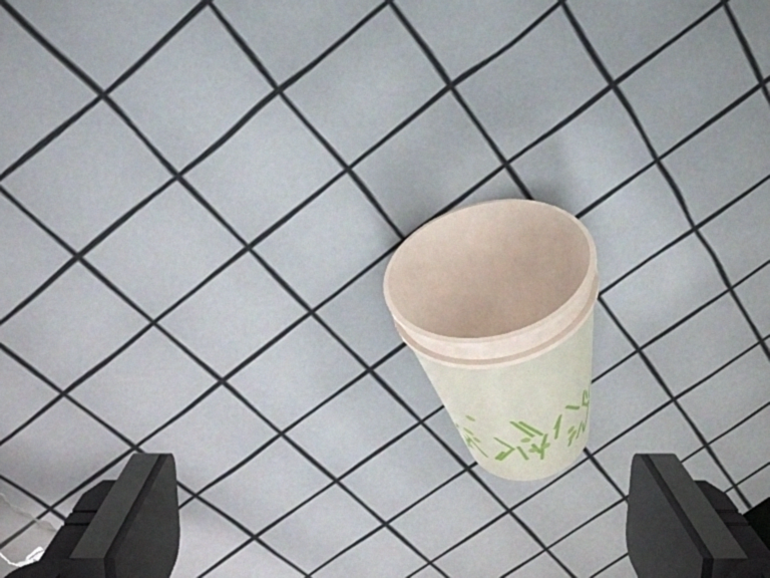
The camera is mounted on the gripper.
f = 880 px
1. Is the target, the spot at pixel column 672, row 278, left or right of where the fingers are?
Right.
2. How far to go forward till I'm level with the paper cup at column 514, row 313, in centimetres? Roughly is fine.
18cm.
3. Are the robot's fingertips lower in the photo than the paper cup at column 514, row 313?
Yes.
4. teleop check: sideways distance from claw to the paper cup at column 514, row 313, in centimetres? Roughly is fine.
5cm right.
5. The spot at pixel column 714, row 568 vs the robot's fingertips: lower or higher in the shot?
Lower.
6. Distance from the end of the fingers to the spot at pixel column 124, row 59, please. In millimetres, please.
179mm.
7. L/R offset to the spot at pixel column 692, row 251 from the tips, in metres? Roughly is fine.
0.12m right.
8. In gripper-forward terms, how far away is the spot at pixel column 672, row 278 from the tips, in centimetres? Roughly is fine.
20cm.
